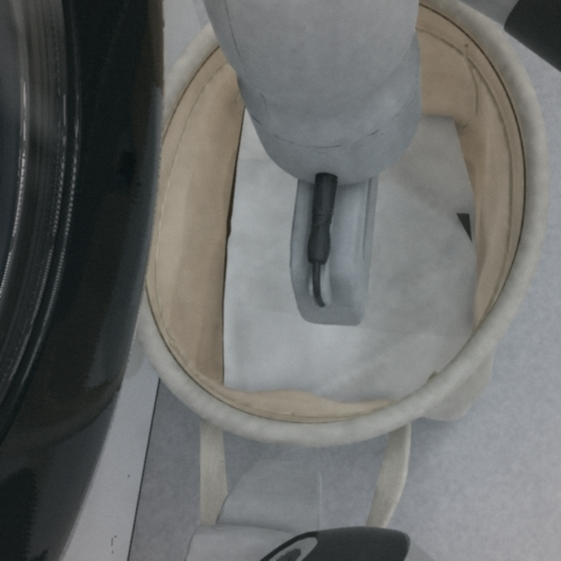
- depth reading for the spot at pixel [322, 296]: 430 mm
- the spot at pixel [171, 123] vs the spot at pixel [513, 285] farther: The spot at pixel [171, 123]
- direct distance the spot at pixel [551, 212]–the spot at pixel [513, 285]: 262 mm
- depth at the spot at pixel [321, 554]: 293 mm
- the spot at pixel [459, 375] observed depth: 502 mm
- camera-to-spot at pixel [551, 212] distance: 743 mm
